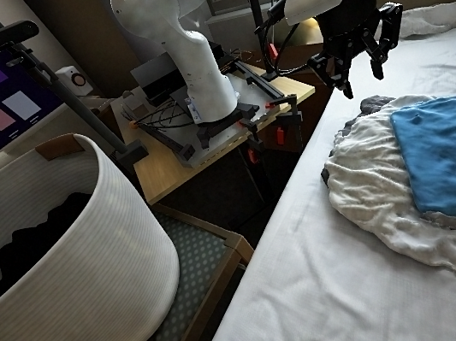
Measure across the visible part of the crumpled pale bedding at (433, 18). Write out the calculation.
Real size ≈ 11.3 cm
Endpoints: (432, 5), (436, 33)
Size in pixels = √((436 - 432)² + (33 - 5)²) = 28 px
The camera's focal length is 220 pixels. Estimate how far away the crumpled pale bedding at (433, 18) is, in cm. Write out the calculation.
Depth = focal length × real size / size in pixels = 220 × 11.3 / 28 = 88.8 cm
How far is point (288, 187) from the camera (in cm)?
64.0
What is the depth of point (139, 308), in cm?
43.8
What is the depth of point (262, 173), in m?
1.166
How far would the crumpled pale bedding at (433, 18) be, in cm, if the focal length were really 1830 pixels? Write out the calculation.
Depth = focal length × real size / size in pixels = 1830 × 11.3 / 28 = 738.5 cm
